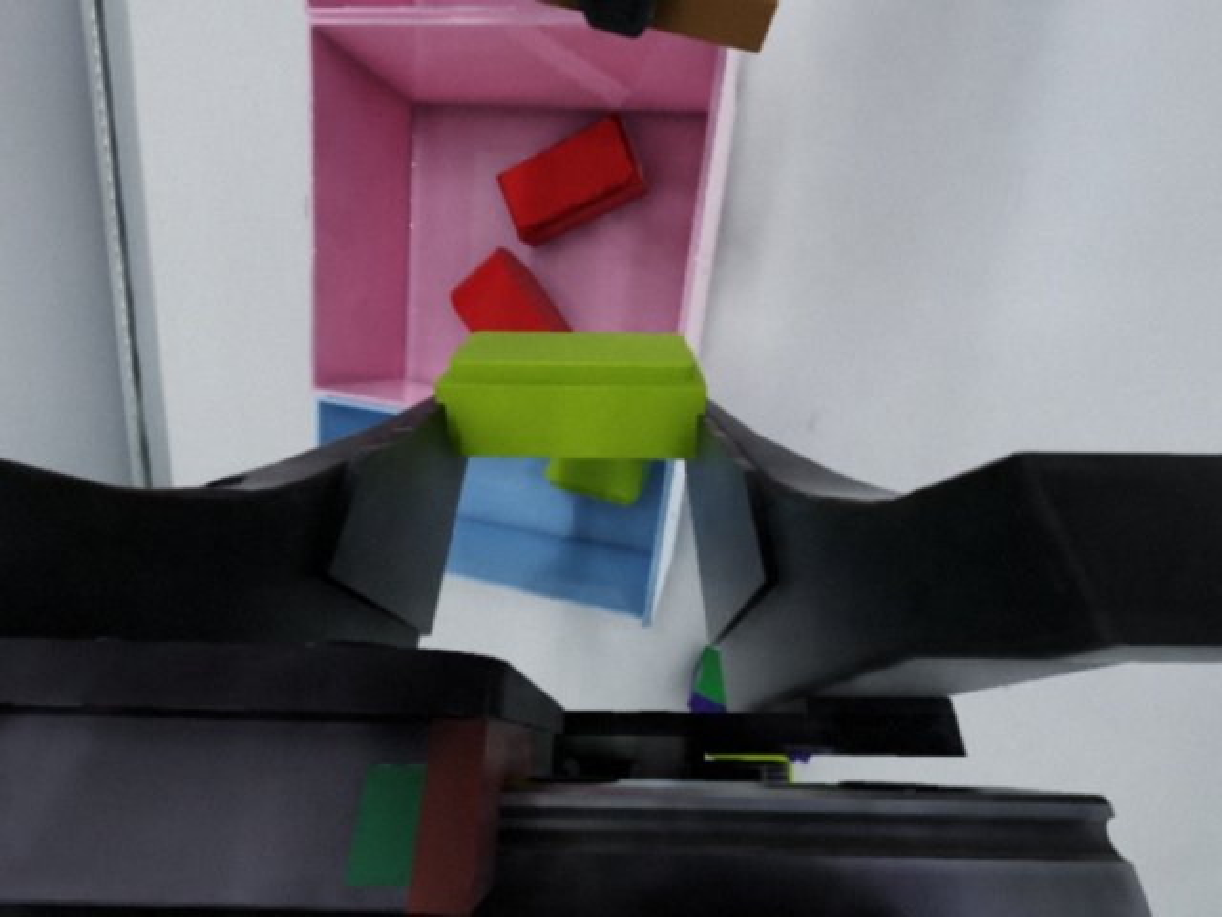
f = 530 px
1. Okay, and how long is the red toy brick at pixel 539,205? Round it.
6 centimeters
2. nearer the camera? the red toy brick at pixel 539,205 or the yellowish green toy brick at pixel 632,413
the yellowish green toy brick
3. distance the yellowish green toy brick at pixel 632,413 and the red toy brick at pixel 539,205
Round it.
16 centimeters
